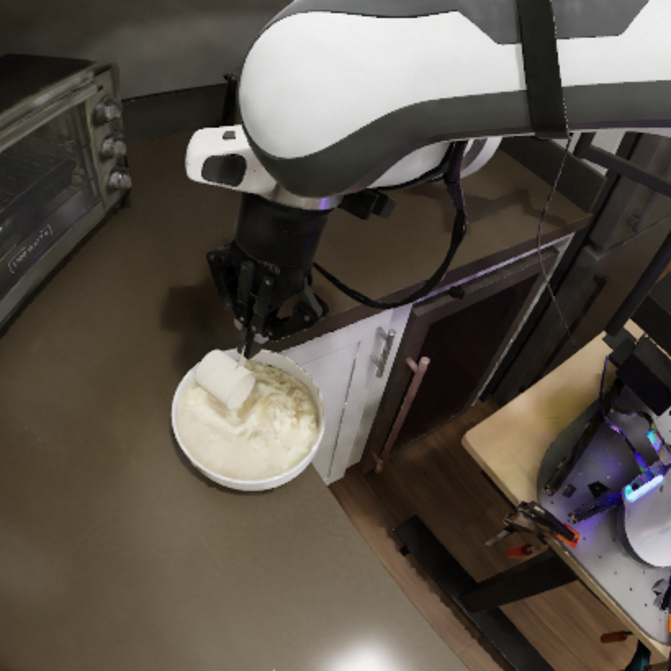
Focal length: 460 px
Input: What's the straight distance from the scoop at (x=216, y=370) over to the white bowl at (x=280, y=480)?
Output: Around 0.124 m
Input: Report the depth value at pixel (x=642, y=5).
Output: Around 0.096 m
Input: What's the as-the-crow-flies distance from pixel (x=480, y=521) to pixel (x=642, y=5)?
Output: Around 1.539 m
